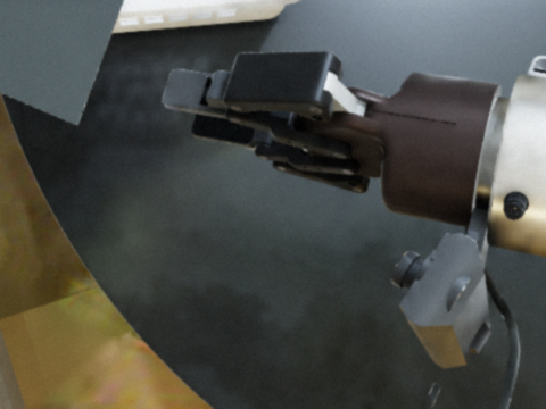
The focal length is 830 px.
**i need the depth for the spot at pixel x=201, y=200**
633 mm

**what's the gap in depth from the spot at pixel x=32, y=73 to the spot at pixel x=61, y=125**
130 mm

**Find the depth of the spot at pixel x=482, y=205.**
400 mm

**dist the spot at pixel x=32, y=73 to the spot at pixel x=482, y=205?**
276 mm

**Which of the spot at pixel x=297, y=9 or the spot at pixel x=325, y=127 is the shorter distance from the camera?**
the spot at pixel x=325, y=127

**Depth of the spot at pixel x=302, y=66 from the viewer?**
387 mm

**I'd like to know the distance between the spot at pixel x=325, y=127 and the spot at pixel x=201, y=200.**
237 mm

